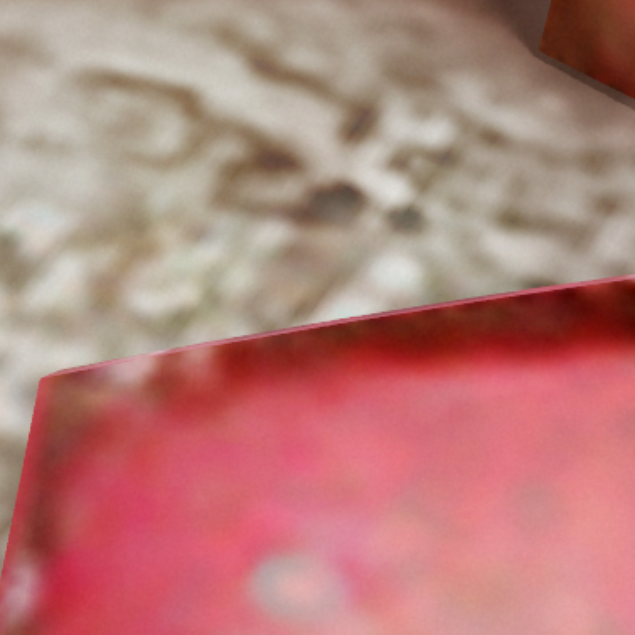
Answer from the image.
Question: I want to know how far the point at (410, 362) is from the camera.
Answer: 4.9 inches

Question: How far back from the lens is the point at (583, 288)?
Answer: 5.1 inches

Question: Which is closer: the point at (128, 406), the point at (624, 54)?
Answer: the point at (128, 406)

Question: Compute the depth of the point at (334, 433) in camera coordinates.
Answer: 4.8 inches

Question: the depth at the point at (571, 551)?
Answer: 4.4 inches

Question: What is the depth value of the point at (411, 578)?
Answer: 4.4 inches

